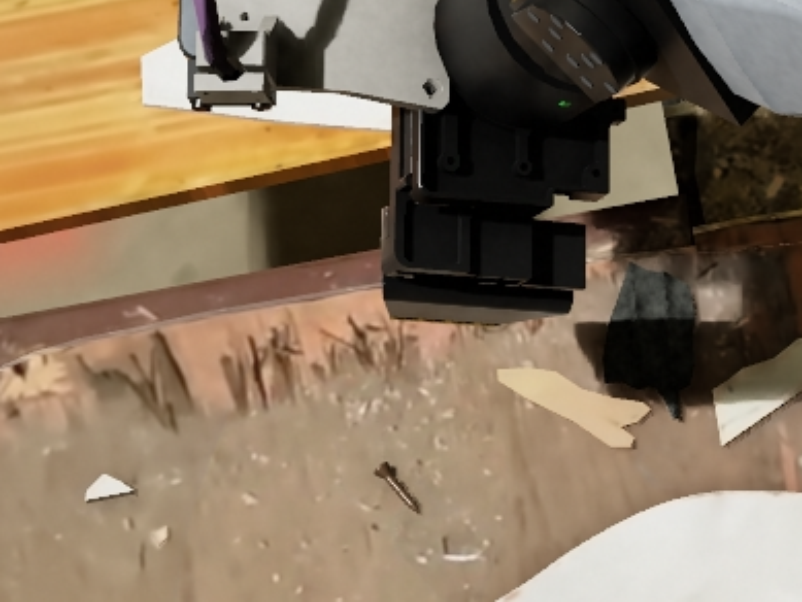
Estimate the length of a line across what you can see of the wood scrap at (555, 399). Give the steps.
Actual size ≈ 4.7 cm
Edges: (498, 379), (628, 425)
Size in the image = √((628 − 498)² + (425 − 379)²) = 138 px
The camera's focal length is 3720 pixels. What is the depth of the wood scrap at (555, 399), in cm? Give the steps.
Distance from the camera = focal length × actual size ÷ size in the image = 3720 × 4.7 ÷ 138 = 126.7 cm
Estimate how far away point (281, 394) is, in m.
1.244
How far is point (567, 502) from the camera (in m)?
1.218
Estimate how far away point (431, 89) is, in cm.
108.4
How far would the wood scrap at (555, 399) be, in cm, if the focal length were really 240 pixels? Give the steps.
Distance from the camera = focal length × actual size ÷ size in the image = 240 × 4.7 ÷ 138 = 8.2 cm
